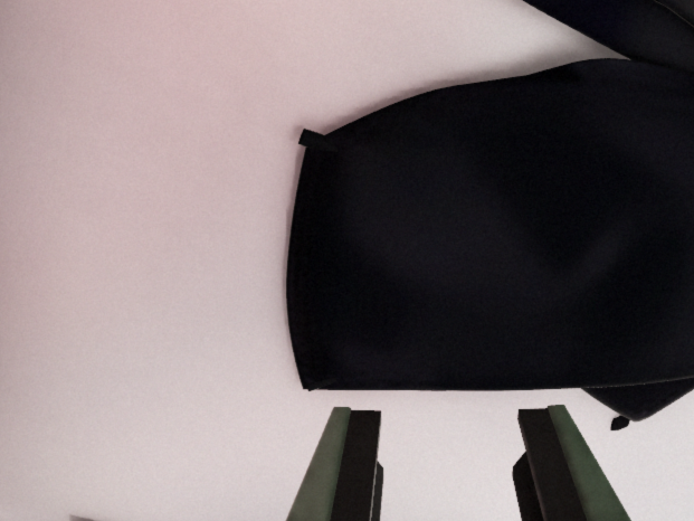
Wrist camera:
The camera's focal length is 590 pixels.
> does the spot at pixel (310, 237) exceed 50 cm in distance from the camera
No
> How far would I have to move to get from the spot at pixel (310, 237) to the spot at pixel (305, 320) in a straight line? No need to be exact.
4 cm
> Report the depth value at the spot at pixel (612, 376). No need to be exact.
25 cm
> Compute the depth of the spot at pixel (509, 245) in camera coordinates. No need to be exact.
22 cm
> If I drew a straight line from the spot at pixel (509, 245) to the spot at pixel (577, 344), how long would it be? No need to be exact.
6 cm
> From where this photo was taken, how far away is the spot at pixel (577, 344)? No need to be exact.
24 cm
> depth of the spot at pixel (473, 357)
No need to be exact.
25 cm
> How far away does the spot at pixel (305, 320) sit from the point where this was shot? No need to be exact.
24 cm
